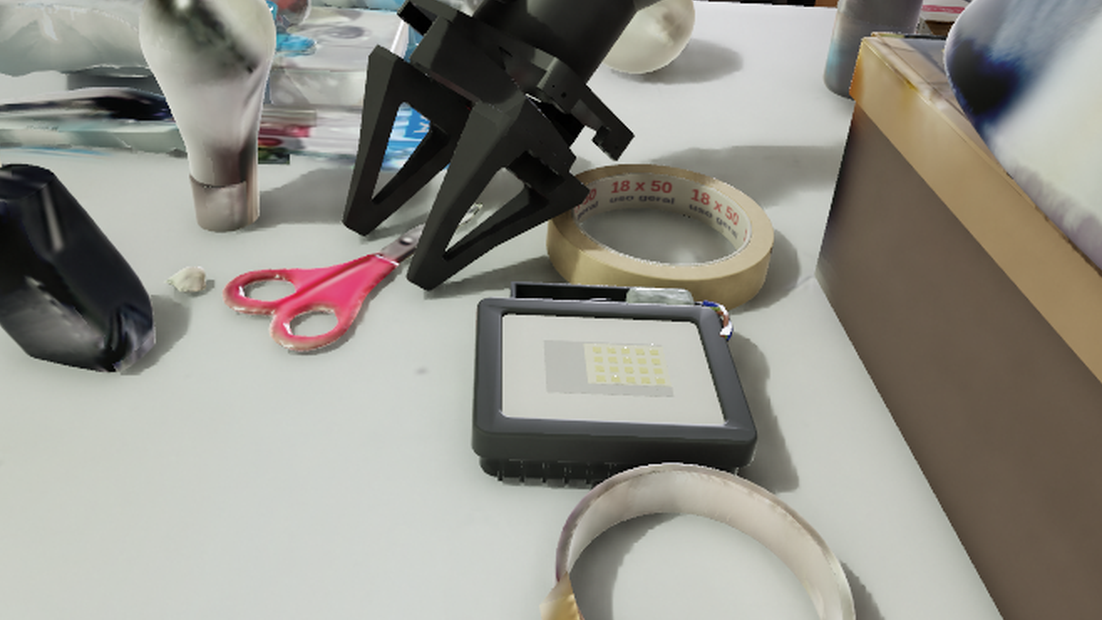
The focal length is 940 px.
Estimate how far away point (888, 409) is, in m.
0.34
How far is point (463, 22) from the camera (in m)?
0.38
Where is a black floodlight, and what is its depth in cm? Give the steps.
Pixel: (643, 389)
Edge pixels: (474, 380), (743, 390)
Size in the image = sqrt((743 - 474)**2 + (390 - 380)**2) = 269 px
True size ~ 8.9 cm
Depth = focal length * true size / size in the image = 940 * 8.9 / 269 = 31.1 cm
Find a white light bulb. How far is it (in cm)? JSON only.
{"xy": [205, 56], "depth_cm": 36.1}
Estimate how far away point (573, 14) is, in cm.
37.5
